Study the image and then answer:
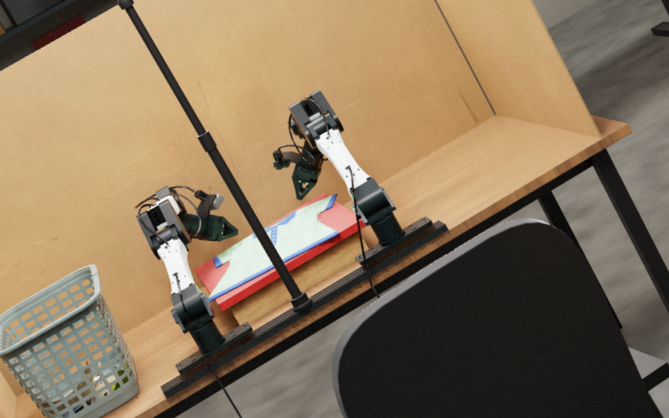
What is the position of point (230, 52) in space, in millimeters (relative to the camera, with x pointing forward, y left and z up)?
(4688, 288, 434)

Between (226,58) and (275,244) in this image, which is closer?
(275,244)

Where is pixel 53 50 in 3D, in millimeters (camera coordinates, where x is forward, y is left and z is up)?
(4592, 760, 428)

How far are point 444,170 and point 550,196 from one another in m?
0.45

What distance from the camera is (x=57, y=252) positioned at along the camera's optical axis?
4.68m

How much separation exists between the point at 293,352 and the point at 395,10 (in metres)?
1.98

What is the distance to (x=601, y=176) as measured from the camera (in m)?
4.18

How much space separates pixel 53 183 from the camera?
182.88 inches

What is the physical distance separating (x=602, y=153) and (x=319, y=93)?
0.71 metres

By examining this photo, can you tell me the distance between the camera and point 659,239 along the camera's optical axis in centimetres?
550.8

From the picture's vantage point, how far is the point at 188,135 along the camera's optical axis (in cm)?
470.0

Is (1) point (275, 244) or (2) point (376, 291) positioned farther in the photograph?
(1) point (275, 244)

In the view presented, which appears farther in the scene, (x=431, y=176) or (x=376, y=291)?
(x=431, y=176)

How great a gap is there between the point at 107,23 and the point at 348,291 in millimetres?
1113

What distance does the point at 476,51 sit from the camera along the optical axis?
15.380 ft

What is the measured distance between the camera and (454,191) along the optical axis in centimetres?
435.1

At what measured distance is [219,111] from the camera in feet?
15.44
